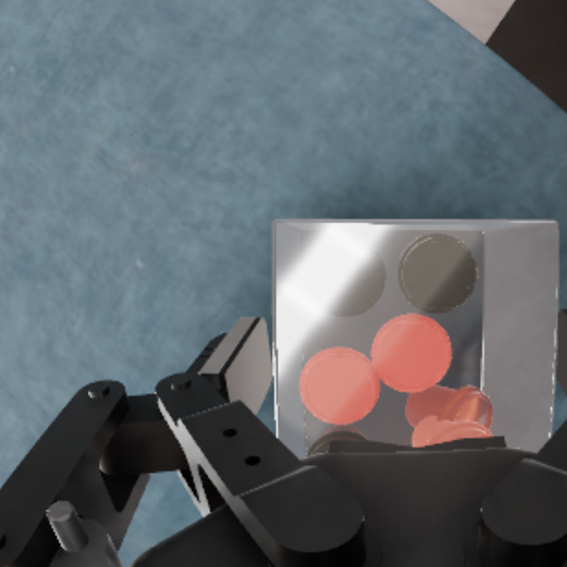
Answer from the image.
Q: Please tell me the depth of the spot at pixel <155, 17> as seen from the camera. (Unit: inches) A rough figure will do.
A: Roughly 8 inches from the viewpoint.
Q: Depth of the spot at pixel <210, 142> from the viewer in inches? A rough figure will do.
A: Its depth is about 8 inches.
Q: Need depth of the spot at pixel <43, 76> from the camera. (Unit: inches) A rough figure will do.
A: Close to 9 inches.
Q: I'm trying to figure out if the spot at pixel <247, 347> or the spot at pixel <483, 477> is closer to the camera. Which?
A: The spot at pixel <483, 477> sits closer.
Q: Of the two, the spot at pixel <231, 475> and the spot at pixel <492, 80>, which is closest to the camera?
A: Looks like the spot at pixel <231, 475>.
